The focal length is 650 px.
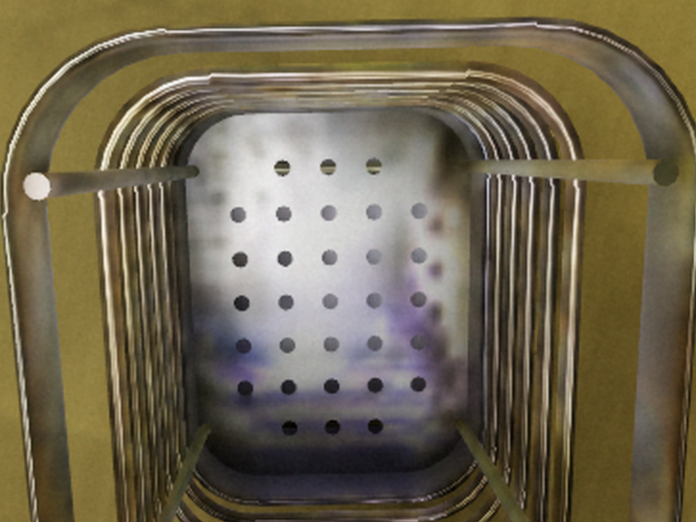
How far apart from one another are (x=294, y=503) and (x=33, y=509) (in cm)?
9.6

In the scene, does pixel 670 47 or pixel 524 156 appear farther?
pixel 670 47

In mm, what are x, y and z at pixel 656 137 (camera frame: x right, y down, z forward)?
(35, -14, 78)

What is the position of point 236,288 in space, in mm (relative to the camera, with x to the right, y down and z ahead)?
(-28, 7, 164)

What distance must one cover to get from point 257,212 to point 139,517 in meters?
0.075

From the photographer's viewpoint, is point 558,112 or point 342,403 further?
point 342,403

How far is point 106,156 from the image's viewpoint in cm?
9.7

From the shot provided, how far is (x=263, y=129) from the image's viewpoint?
158mm

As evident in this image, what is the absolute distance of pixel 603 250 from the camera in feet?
0.595

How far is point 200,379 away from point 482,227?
80 millimetres

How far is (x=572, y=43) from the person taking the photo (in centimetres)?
7.3

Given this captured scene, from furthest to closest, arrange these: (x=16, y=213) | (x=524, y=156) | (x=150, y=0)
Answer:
(x=150, y=0)
(x=524, y=156)
(x=16, y=213)

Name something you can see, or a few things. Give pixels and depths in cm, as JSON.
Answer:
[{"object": "metal wire basket", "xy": [300, 290], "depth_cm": 16.5}]

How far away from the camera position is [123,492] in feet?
0.345

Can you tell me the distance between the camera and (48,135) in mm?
74

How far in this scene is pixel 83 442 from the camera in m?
0.181

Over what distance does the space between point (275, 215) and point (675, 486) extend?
10.8cm

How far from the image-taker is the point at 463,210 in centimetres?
16.4
